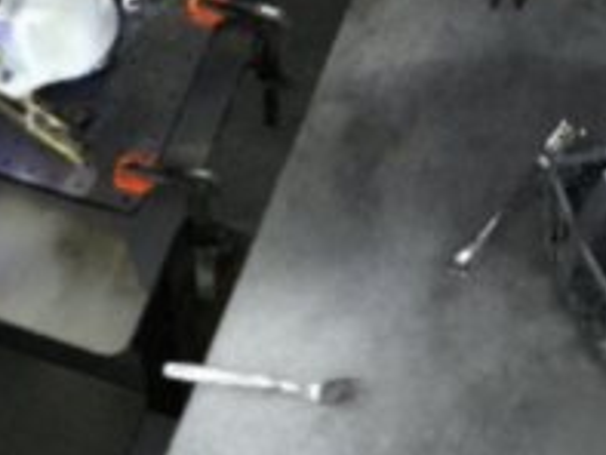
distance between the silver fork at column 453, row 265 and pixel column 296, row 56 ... 1.3 metres.
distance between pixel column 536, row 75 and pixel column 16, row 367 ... 1.2 metres.
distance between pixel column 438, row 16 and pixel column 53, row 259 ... 0.5 metres.
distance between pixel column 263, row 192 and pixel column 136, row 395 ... 0.4 metres.
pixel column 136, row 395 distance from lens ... 2.4 metres.
